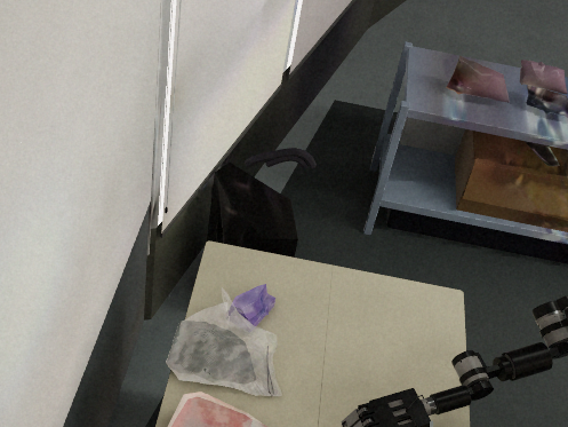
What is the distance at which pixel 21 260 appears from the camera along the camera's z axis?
1530 mm

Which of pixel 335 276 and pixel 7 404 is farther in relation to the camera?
pixel 335 276

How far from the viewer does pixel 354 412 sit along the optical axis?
202.4cm

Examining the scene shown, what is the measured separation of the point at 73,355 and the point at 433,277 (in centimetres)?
193.3

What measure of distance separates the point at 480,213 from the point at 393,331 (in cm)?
139.3

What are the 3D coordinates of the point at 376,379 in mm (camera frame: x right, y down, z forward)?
(252, 449, 2281)

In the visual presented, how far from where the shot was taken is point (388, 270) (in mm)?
3646

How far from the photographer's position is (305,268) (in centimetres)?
253.5

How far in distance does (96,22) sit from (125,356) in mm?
1581

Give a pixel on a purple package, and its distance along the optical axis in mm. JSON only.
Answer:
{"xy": [258, 306], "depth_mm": 2348}

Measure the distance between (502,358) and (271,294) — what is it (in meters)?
0.685

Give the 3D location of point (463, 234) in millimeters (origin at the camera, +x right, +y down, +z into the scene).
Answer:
(814, 93, 3784)

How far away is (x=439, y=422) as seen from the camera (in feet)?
7.253

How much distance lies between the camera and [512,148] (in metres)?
3.572

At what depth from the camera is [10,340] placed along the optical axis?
157.2 centimetres

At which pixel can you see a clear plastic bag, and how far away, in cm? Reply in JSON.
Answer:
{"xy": [246, 346], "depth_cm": 221.8}

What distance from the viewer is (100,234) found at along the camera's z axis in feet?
7.026

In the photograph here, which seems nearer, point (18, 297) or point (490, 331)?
point (18, 297)

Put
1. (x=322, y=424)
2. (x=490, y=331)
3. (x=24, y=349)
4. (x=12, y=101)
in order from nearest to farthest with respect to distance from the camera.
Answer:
(x=12, y=101), (x=24, y=349), (x=322, y=424), (x=490, y=331)
